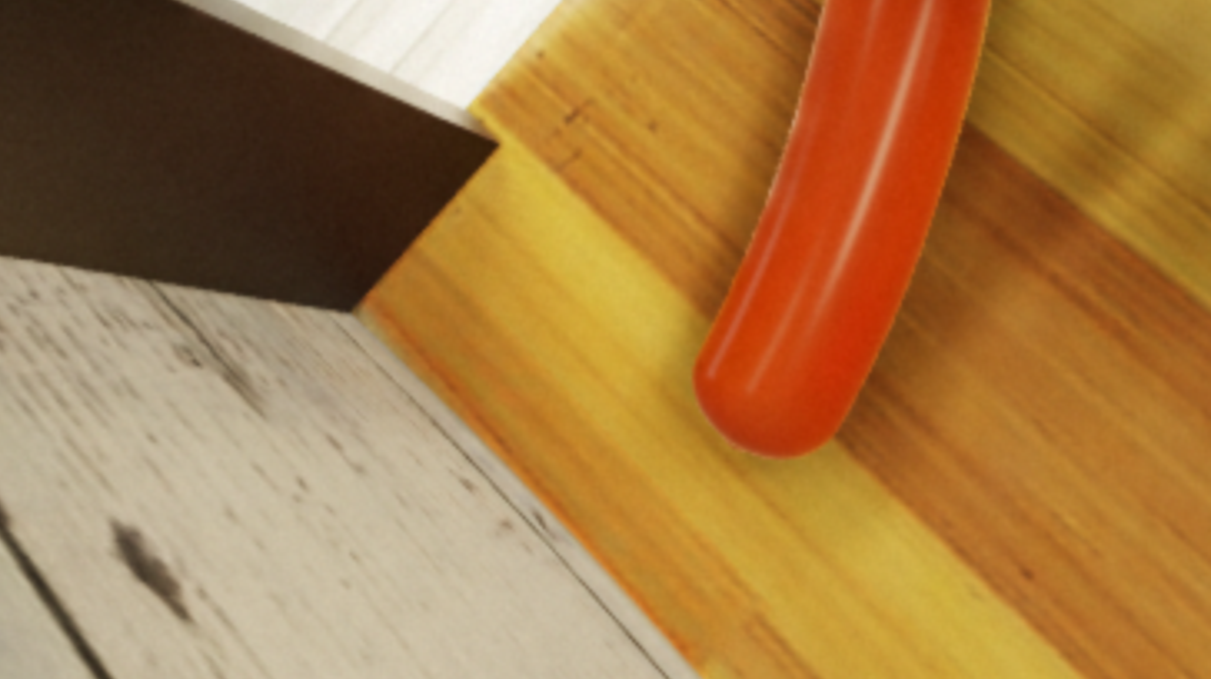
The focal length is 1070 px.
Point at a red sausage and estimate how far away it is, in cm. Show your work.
Pixel: (800, 277)
Opposite edges: (792, 127), (944, 178)
Apparent span = sqrt((944 - 792)^2 + (178 - 127)^2) = 160 px
Real span ≈ 2.6 cm
Distance = focal length * real span / apparent span = 1070 * 2.6 / 160 = 17.4 cm
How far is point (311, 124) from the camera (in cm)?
17.2
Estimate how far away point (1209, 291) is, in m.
0.18
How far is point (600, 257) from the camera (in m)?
0.21
